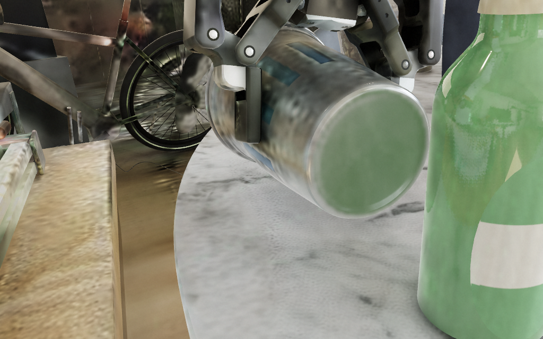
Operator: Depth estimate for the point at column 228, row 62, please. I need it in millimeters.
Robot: It's roughly 209 mm from the lens.
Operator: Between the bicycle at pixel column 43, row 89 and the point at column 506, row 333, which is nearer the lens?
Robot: Going with the point at column 506, row 333.
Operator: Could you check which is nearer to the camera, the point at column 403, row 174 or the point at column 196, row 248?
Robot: The point at column 403, row 174, by the look of it.
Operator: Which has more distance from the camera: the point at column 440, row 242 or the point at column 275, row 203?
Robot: the point at column 275, row 203
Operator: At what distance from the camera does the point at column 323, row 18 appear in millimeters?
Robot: That's 224 mm.
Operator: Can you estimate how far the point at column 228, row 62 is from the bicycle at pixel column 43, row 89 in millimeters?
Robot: Roughly 1964 mm in a straight line.
